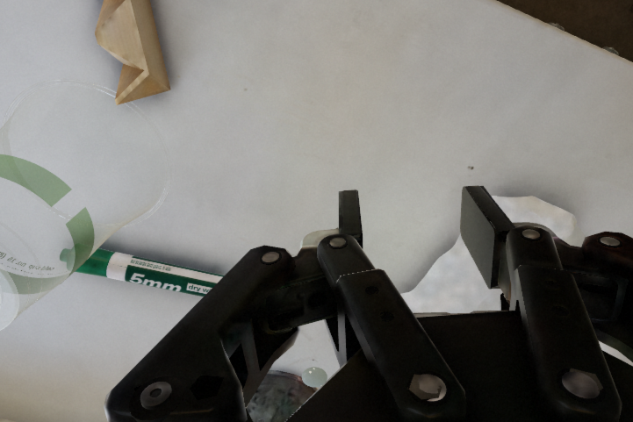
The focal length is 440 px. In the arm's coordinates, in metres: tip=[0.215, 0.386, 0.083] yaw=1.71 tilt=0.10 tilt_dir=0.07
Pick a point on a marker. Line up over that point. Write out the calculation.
Marker: pixel (118, 267)
Where the gripper would land: (387, 127)
Offset right in the image ≈ -0.168 m
Offset up in the image ≈ -0.080 m
Image right, in the arm's axes = (cos(yaw), sin(yaw)) = (cos(1.71), sin(1.71)) = (-0.139, 0.990)
Image up, in the arm's axes = (-sin(yaw), cos(yaw)) = (-0.990, -0.139)
Move = offset right × image right + offset up × image up = -0.168 × (-0.139, 0.990) + (-0.080) × (-0.990, -0.139) = (0.103, -0.155) m
New position = tip + move = (0.215, 0.386) + (0.103, -0.155) = (0.318, 0.231) m
Distance to move = √(0.103² + (-0.155)²) = 0.186 m
Lined up before the move (within 0.02 m)? 0.186 ≥ 0.02, so no
